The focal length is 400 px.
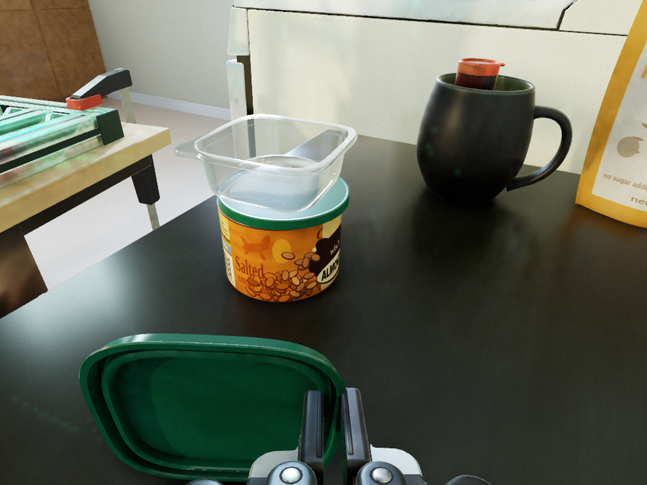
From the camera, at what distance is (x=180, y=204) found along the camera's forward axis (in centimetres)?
194.6

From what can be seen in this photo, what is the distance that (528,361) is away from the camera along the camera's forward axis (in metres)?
0.235

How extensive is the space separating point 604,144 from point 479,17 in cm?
28.0

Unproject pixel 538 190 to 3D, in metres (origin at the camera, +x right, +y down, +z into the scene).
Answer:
(0.233, -0.056, 0.436)

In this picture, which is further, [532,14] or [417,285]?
[532,14]

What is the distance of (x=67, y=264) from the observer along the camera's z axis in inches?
59.83

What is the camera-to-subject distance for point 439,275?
0.993ft

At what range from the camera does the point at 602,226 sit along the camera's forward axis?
372 mm

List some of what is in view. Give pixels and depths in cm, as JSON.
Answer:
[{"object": "clear plastic container", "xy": [241, 138], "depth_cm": 28.3}, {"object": "black mug", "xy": [487, 153], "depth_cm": 35.6}]

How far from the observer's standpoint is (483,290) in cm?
28.9

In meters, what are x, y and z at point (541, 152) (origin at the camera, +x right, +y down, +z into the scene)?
(0.319, -0.132, 0.588)

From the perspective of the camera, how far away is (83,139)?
20.64 inches

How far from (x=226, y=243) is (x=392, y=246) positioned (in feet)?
0.458

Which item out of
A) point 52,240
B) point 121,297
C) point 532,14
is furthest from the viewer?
point 52,240

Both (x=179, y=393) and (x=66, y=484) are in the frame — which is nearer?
(x=179, y=393)

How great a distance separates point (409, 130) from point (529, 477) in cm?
57.0

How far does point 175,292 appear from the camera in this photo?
0.917 ft
